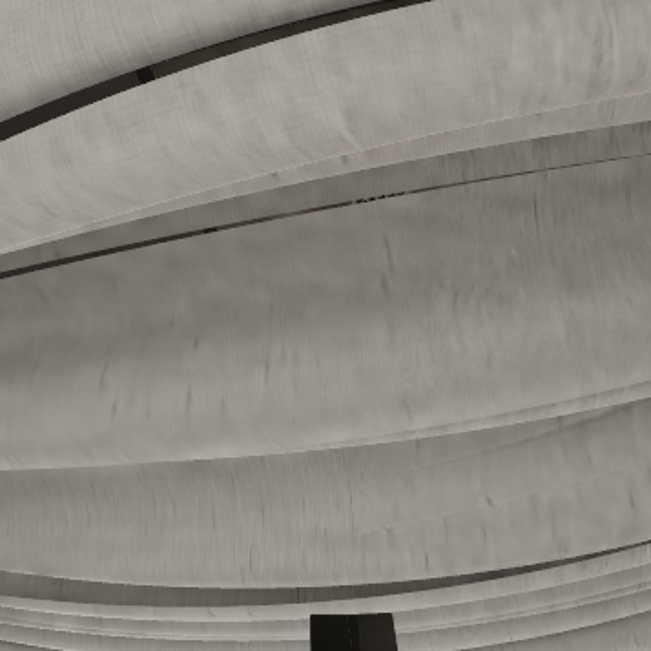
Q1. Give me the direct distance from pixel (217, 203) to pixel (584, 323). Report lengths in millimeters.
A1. 259 mm

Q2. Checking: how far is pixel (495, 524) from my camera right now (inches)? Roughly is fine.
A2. 18 in

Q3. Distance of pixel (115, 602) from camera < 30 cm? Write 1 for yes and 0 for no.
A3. 0

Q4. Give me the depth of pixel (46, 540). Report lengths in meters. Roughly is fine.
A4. 0.56 m

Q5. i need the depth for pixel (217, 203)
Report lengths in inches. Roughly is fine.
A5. 16 in

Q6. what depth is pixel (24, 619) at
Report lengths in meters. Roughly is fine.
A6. 0.67 m

